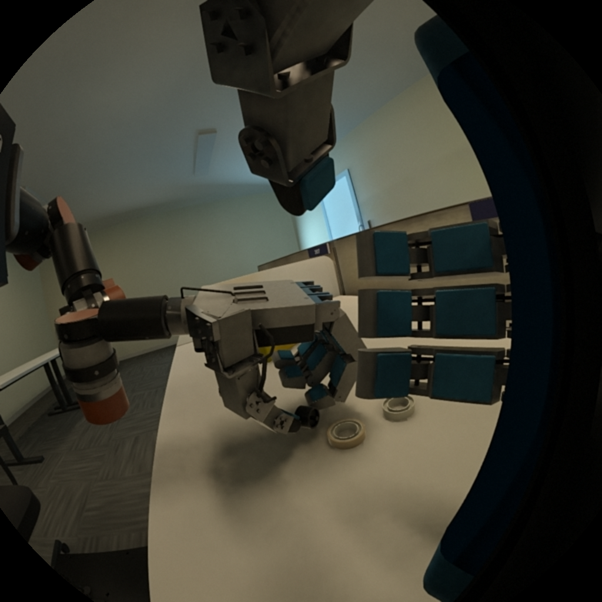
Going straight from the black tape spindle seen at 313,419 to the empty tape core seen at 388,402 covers 9.2 cm.
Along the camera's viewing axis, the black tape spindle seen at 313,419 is 25.1 cm out.
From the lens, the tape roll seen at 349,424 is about 25.3 cm away.
